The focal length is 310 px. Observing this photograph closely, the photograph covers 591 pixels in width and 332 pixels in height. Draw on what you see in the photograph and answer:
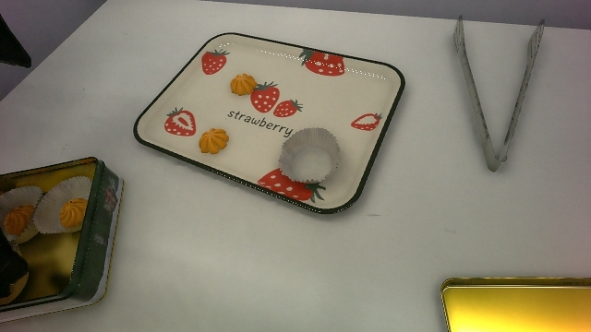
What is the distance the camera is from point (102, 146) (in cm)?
47.7

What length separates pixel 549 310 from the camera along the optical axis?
0.957 ft

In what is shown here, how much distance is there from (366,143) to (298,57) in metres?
0.21

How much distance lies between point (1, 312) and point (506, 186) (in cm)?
56.3

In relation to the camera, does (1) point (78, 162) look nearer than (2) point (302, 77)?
Yes

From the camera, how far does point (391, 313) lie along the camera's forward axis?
0.31 m

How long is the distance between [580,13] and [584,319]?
0.47 meters

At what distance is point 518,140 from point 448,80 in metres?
0.13

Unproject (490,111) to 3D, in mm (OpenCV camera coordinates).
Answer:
(270, -76, 424)

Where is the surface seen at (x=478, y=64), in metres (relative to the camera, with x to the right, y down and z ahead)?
(0.283, -0.158, 0.474)

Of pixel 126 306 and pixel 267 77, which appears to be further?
pixel 267 77

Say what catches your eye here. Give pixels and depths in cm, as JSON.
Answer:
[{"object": "white paper cup", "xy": [292, 156], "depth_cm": 41.0}, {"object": "orange flower cookie", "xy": [209, 144], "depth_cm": 42.9}]

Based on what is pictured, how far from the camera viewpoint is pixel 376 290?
32.1cm

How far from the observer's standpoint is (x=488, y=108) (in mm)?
427

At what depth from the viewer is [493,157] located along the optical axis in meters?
0.36

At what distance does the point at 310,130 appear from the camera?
0.40 m

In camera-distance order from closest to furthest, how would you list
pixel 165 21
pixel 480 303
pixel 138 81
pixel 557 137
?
pixel 480 303 < pixel 557 137 < pixel 138 81 < pixel 165 21

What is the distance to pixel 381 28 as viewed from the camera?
549 millimetres
